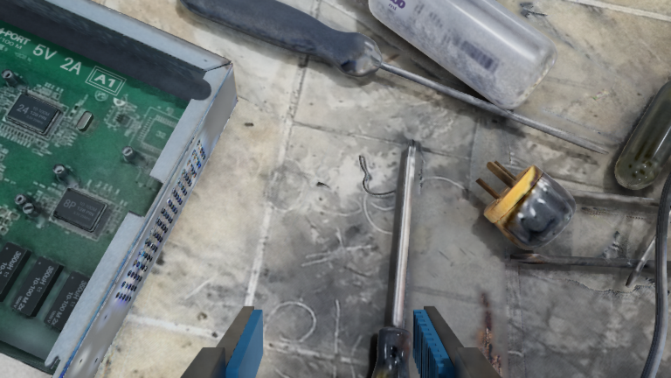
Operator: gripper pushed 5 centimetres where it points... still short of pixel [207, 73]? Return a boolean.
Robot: true
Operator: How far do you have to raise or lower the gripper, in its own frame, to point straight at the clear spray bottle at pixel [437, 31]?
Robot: up by 11.8 centimetres
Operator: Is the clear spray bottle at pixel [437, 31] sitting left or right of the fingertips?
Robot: right
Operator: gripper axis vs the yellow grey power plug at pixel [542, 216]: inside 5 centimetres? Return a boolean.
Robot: false
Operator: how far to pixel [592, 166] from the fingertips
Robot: 19.8 centimetres
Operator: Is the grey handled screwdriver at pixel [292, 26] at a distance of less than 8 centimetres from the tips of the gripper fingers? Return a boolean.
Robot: false
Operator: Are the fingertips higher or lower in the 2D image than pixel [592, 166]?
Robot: lower
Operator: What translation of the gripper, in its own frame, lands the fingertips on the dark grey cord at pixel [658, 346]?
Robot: right by 14.0 centimetres, down by 2.7 centimetres, forward by 5.6 centimetres
